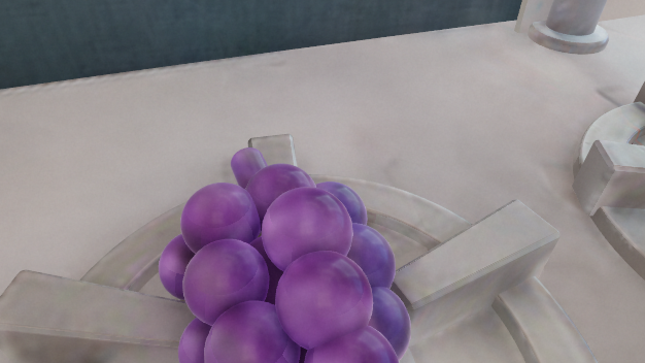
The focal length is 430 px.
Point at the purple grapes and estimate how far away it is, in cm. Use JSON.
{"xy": [246, 287], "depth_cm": 7.5}
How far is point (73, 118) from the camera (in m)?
0.19
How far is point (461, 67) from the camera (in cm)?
22.0
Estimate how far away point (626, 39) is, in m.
0.24
